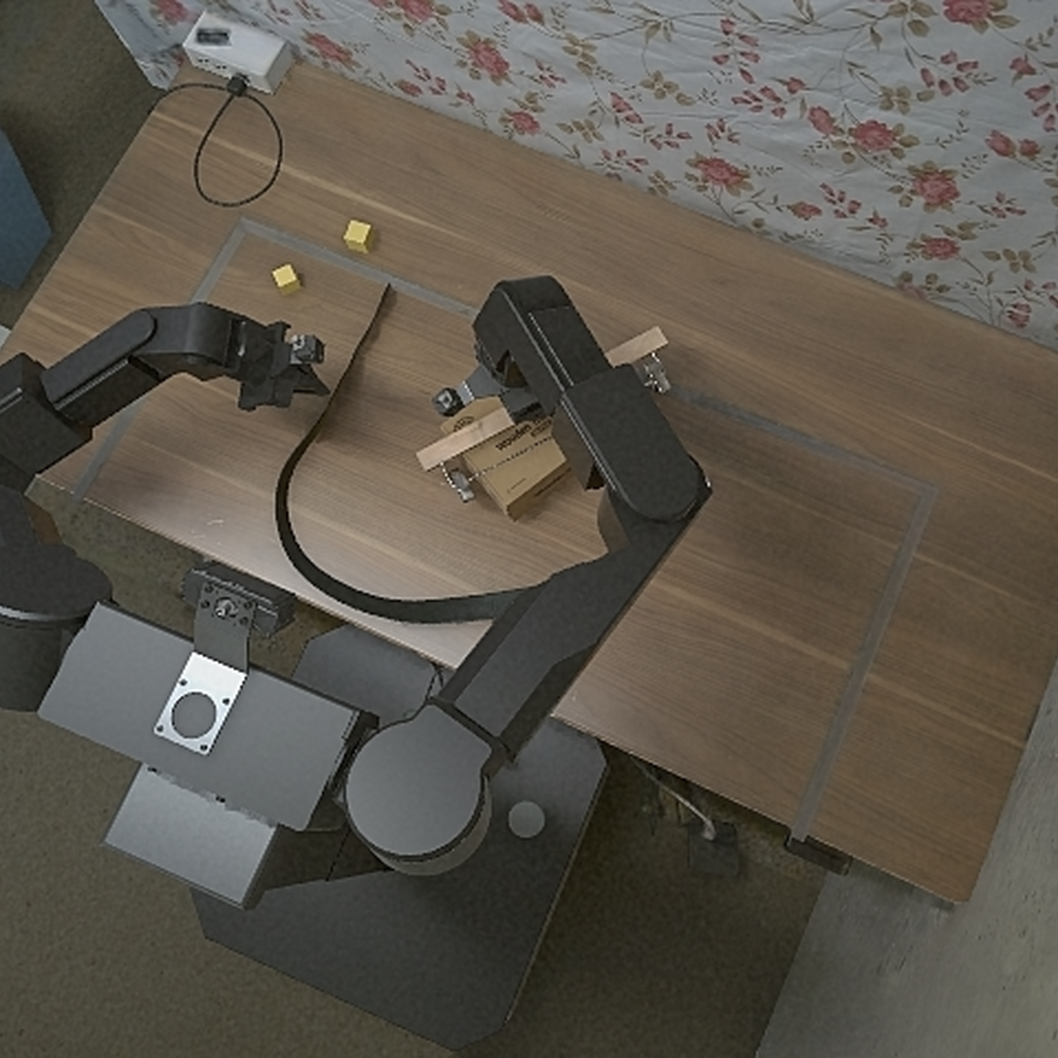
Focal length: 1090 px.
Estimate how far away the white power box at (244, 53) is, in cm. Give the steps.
Real span ≈ 14.8 cm
Edges: (189, 33), (288, 70)
Apparent span = √((288 − 189)² + (70 − 33)²) = 106 px
Distance = focal length × real span ÷ apparent span = 1090 × 14.8 ÷ 106 = 152.2 cm
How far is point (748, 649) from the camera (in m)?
1.396
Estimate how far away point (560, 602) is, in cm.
101.5
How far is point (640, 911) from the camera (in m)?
2.139
